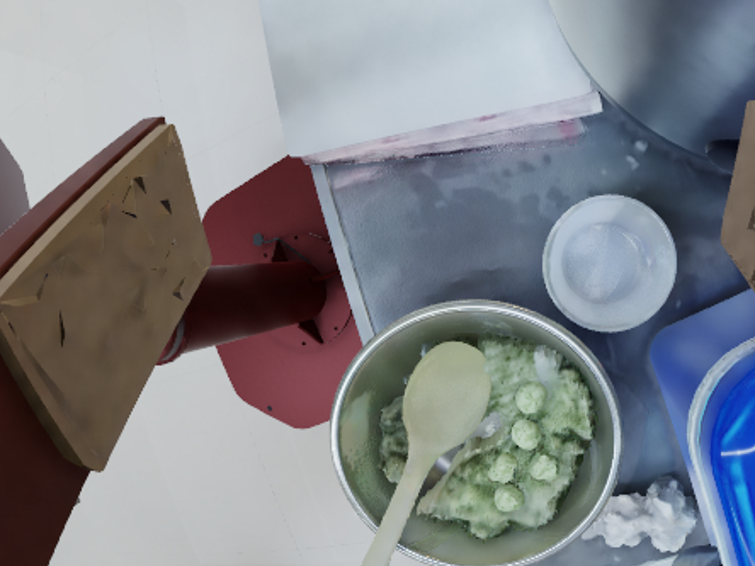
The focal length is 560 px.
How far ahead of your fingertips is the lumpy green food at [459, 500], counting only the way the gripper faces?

~16.9 cm.

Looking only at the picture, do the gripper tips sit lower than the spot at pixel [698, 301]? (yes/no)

No.

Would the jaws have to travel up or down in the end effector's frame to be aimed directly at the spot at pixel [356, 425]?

Down.

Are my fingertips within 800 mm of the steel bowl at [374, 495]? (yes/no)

Yes.

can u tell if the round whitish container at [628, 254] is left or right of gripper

Right.

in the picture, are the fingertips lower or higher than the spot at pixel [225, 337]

Higher.

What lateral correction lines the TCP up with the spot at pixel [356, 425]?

Left 7.2 cm.

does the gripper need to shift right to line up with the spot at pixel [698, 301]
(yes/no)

Yes.

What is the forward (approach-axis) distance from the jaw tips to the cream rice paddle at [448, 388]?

~22.7 cm.

